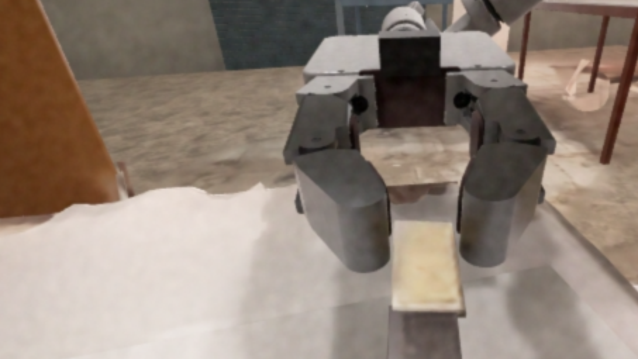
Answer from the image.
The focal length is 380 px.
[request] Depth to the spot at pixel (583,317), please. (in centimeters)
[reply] 18.4 centimeters
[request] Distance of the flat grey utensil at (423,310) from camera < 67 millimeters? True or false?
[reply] false
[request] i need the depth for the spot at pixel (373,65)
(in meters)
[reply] 0.284 meters
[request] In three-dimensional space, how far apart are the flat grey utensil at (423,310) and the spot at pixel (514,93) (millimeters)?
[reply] 152 millimeters
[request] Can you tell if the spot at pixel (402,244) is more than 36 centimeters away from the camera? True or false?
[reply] false
